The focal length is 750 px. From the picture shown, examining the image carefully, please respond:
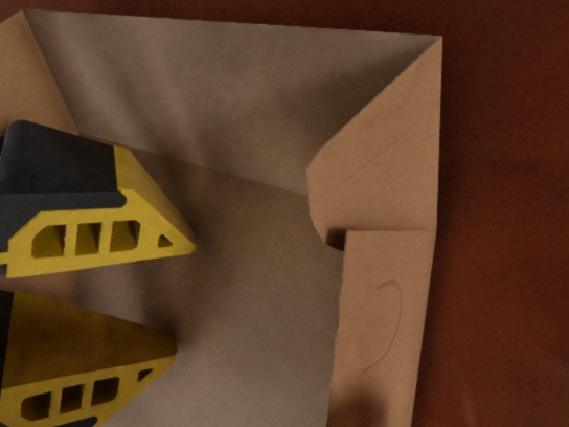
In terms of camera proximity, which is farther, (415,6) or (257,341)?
(257,341)

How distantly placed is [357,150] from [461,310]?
0.060 m

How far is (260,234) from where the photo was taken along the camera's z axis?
0.234m

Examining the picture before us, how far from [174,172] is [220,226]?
0.030 metres

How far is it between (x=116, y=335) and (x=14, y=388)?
45 mm

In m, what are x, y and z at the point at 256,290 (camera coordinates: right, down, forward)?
(-0.009, 0.024, 0.238)

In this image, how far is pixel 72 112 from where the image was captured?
0.304 metres

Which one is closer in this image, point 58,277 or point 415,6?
point 415,6

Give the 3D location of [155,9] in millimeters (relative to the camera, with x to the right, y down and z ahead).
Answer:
(-45, -71, 266)

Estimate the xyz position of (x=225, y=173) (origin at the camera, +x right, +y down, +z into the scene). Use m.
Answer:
(-0.019, -0.013, 0.243)

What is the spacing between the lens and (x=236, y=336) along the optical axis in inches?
9.74

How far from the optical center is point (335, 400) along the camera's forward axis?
15.3 cm

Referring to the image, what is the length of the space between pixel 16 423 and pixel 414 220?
146 millimetres

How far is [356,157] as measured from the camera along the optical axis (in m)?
0.149

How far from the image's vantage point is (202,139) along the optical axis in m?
0.244

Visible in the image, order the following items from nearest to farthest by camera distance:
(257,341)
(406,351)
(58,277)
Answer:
(406,351) → (257,341) → (58,277)

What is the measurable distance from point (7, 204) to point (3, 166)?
2.0cm

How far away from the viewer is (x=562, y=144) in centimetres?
16.2

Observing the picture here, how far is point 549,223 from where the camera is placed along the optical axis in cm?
16.6

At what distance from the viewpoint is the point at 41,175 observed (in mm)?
217

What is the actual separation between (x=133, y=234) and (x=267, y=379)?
63mm

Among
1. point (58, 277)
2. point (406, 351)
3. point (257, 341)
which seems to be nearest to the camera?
point (406, 351)
